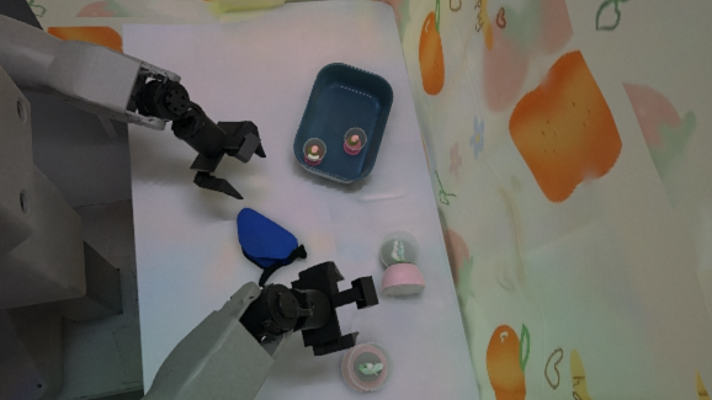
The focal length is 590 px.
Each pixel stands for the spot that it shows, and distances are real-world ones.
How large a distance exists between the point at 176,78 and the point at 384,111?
0.452 m

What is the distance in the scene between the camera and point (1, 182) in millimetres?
617

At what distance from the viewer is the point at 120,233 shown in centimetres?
158.2

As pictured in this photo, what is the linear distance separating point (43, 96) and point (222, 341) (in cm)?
157.8

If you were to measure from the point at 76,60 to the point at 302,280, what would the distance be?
471 mm

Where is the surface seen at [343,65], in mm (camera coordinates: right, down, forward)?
(-27, -278, 1214)

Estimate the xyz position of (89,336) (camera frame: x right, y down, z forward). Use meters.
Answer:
(-0.681, 0.349, 1.490)

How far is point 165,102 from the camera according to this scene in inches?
35.21

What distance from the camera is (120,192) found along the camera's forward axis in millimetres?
1859

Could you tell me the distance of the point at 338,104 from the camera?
1249 millimetres

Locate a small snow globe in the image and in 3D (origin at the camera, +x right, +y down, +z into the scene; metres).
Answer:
[311,153], at (-0.088, -0.091, 1.142)

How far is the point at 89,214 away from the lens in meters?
1.585

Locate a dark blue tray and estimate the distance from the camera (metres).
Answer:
(340, 105), 1.249 metres

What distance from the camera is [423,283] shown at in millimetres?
1086

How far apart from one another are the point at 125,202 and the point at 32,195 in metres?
0.934

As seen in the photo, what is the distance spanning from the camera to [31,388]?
1.326 m

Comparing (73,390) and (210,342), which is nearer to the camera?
(210,342)

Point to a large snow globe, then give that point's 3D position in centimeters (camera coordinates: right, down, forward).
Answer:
(373, 374), at (2.9, 29.1, 97.8)

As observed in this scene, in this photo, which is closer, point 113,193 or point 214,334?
point 214,334

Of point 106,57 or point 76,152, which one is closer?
point 106,57
